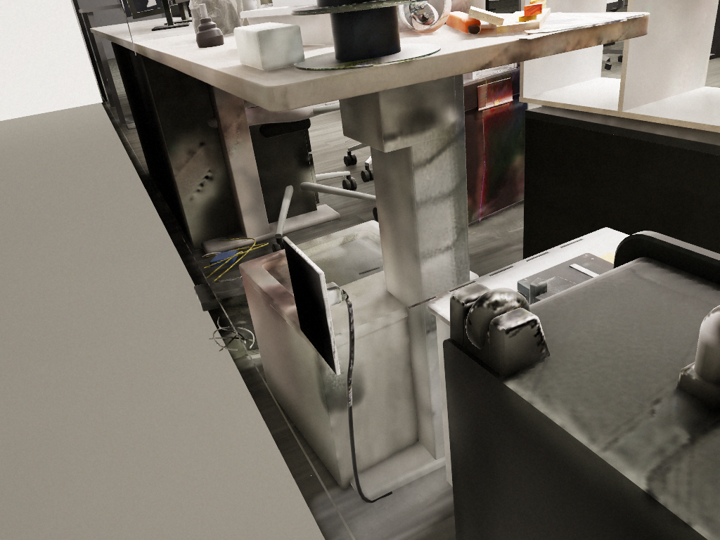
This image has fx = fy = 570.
Query: Give me the depth of the white block at [255, 48].
A: 80 centimeters
B: 49 centimeters
Result: A
Query: Give me the depth of the filament reel at [356, 27].
A: 216 centimeters
B: 107 centimeters
C: 75 centimeters
D: 152 centimeters
Result: C
Query: Give me the depth of point [699, 349].
A: 15 centimeters
B: 33 centimeters
Result: B
